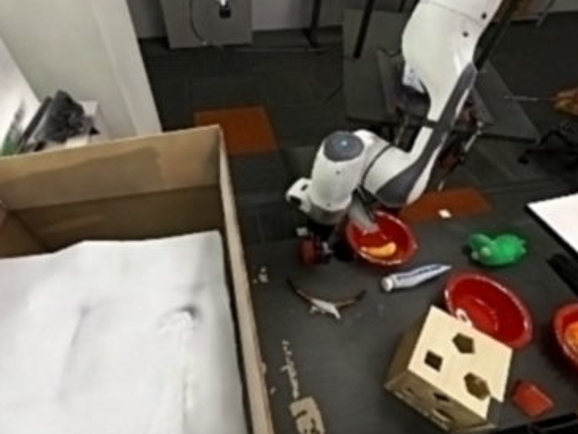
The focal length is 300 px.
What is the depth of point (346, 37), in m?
1.270
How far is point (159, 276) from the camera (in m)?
0.482
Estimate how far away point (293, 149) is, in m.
2.252
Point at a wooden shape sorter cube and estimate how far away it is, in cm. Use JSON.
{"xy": [466, 355], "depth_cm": 53.2}
